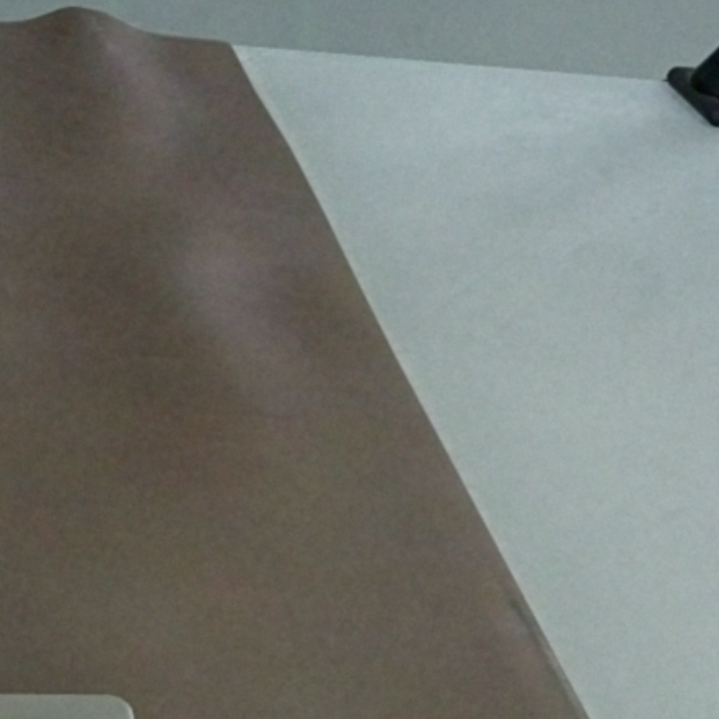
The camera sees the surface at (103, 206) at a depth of 32.4 inches.
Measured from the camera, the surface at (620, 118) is 41.4 inches away.
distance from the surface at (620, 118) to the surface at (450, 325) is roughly 12.1 inches
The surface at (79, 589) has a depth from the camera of 22.5 inches.
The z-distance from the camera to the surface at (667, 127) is 41.4 inches.
